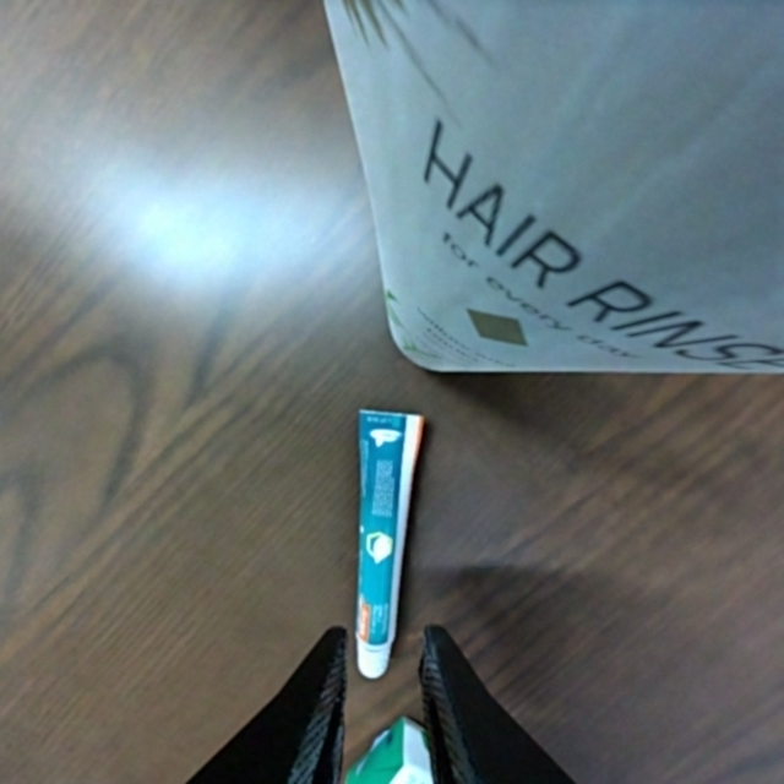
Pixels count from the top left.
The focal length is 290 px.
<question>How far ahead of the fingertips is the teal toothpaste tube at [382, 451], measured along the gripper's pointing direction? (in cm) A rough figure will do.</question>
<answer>6 cm</answer>
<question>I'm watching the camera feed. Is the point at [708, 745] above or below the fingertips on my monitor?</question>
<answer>Below</answer>
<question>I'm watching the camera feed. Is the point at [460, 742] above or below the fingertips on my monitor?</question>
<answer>Below</answer>
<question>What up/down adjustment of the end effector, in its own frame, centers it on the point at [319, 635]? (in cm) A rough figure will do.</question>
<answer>Down 8 cm</answer>
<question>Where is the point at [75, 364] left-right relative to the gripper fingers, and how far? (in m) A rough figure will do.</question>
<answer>Left 0.17 m</answer>
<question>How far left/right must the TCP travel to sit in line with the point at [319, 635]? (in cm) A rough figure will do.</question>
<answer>Left 4 cm</answer>
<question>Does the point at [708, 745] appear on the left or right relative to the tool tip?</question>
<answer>Right</answer>
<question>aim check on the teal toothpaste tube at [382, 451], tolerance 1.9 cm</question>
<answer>No</answer>
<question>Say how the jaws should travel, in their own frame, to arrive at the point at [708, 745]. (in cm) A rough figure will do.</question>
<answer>Right 20 cm, down 15 cm and forward 8 cm</answer>
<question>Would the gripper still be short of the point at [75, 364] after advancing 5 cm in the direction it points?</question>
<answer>Yes</answer>
